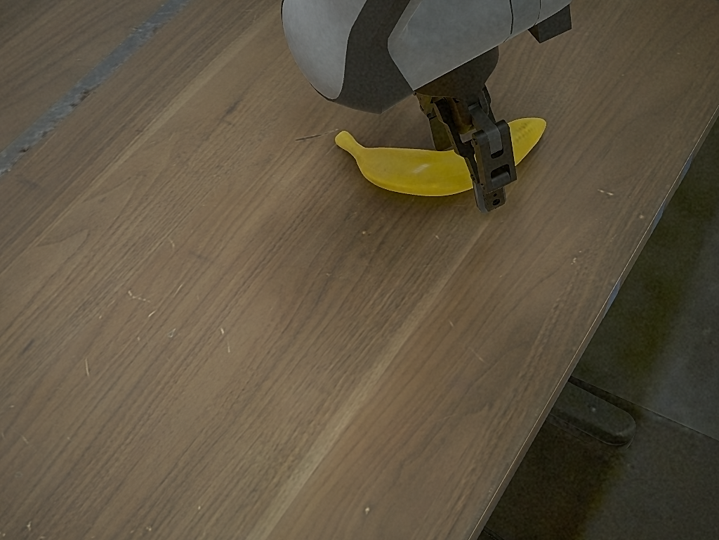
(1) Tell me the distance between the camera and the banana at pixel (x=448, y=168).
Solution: Approx. 1016 mm.
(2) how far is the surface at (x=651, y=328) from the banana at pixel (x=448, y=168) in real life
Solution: Approx. 956 mm.
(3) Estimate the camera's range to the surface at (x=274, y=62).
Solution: Approx. 1151 mm.
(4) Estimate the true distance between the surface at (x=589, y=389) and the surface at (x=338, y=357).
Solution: Approx. 1179 mm.
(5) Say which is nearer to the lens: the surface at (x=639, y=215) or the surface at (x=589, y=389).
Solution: The surface at (x=639, y=215).
